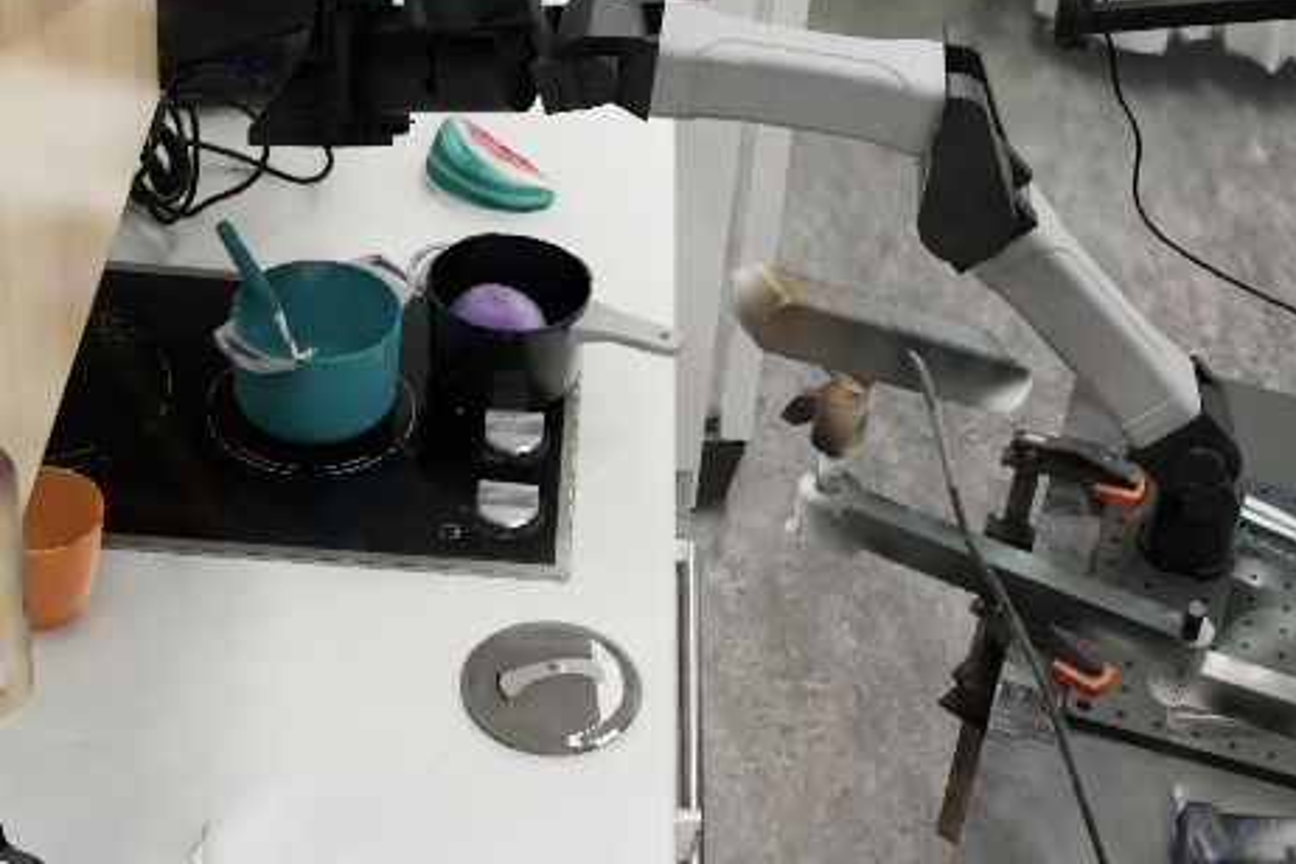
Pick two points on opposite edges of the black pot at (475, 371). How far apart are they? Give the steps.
Real span ≈ 11.7 cm
Opposite edges: (529, 235), (566, 392)
Span in pixels = √((566 - 529)² + (392 - 235)²) = 161 px
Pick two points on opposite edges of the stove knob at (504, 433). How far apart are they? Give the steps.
Real span ≈ 4.2 cm
Opposite edges: (482, 433), (543, 433)
Span in pixels = 543 - 482 = 61 px
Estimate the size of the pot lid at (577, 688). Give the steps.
Real span ≈ 11.2 cm
Opposite edges: (460, 688), (642, 688)
Span in pixels = 642 - 460 = 182 px
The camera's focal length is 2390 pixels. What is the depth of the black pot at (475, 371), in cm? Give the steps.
Distance = focal length × real span / span in pixels = 2390 × 11.7 / 161 = 173.7 cm
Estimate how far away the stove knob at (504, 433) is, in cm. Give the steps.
Distance = focal length × real span / span in pixels = 2390 × 4.2 / 61 = 164.6 cm
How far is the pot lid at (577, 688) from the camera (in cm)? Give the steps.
Distance = focal length × real span / span in pixels = 2390 × 11.2 / 182 = 147.1 cm
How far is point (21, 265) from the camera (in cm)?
78.9
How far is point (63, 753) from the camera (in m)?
1.381
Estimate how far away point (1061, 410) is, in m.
3.191
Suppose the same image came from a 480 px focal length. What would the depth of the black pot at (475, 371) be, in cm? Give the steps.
Distance = focal length × real span / span in pixels = 480 × 11.7 / 161 = 34.9 cm
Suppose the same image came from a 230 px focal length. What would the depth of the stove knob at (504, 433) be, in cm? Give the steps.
Distance = focal length × real span / span in pixels = 230 × 4.2 / 61 = 15.8 cm
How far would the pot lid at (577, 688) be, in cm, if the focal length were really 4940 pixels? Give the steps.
Distance = focal length × real span / span in pixels = 4940 × 11.2 / 182 = 304.0 cm
